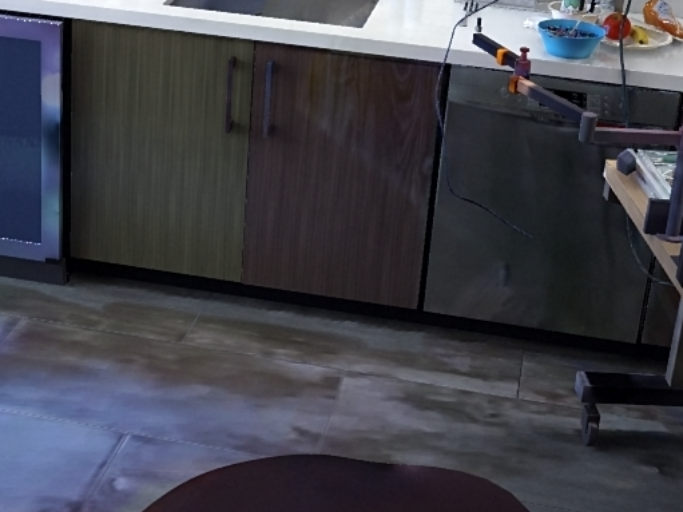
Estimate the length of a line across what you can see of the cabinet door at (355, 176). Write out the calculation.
Physical size ~ 50.7 cm
Edges: (248, 164), (430, 185)
Size in pixels = sqrt((430 - 248)**2 + (185 - 164)**2) = 183 px
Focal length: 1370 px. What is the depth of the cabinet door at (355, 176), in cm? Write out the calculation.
Depth = focal length * physical size / size in pixels = 1370 * 50.7 / 183 = 379.6 cm
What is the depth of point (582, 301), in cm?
374.3
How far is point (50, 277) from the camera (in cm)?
403.5
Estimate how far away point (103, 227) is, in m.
3.98
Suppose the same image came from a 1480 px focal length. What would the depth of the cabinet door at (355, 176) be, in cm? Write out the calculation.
Depth = focal length * physical size / size in pixels = 1480 * 50.7 / 183 = 410.0 cm
